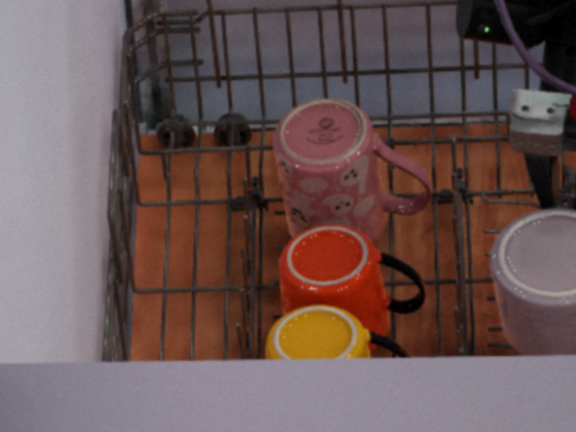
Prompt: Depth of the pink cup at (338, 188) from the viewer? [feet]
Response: 9.8

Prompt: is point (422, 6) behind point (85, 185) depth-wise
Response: yes

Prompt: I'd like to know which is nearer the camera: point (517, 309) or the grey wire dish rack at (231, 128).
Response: point (517, 309)

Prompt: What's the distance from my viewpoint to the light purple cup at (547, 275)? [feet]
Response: 9.0

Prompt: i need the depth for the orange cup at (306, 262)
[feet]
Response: 9.6

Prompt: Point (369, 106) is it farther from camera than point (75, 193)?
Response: yes

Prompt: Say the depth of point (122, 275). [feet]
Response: 9.6

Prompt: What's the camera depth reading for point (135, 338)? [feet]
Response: 10.0

